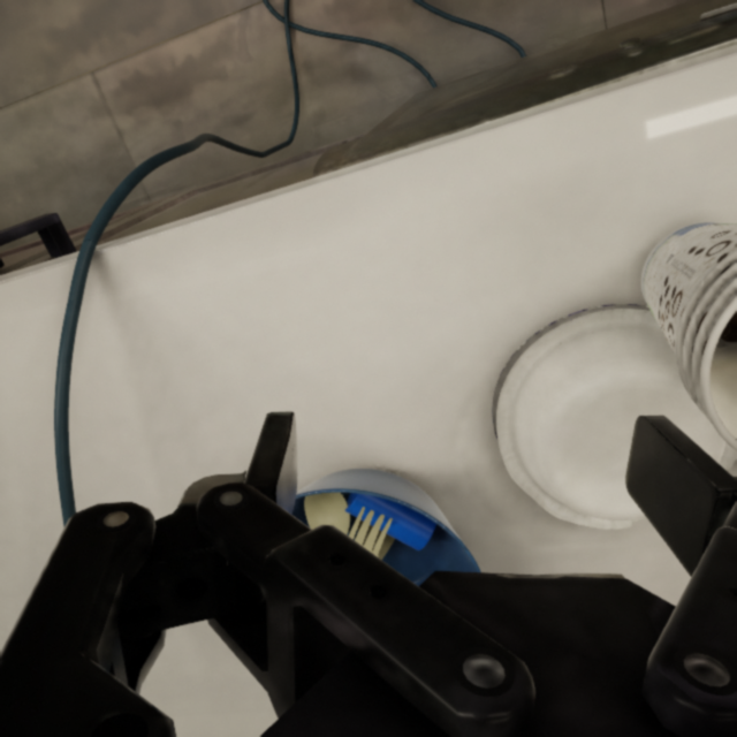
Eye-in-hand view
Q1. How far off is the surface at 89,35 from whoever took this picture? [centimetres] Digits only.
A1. 118.1

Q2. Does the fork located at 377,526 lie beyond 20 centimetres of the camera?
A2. Yes

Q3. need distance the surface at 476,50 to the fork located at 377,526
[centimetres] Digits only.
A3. 94.3

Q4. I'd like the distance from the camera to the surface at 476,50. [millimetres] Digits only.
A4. 1086

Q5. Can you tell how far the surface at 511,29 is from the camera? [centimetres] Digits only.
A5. 106.4

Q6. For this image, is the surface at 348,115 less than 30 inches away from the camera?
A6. No

